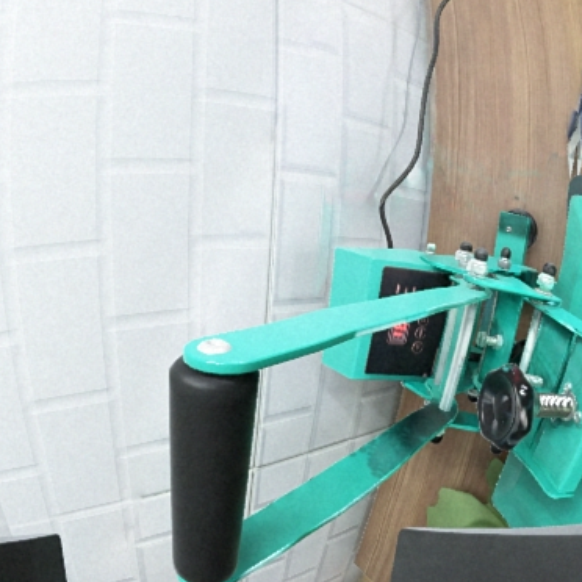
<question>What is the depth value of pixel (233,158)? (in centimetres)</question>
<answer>42.1</answer>
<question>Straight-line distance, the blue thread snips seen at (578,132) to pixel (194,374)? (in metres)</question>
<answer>0.487</answer>
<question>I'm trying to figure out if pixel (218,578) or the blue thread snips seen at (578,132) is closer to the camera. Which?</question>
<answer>pixel (218,578)</answer>
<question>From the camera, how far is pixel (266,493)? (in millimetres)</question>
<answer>562</answer>
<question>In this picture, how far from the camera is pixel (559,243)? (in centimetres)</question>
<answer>41.9</answer>
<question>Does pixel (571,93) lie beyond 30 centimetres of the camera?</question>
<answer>yes</answer>
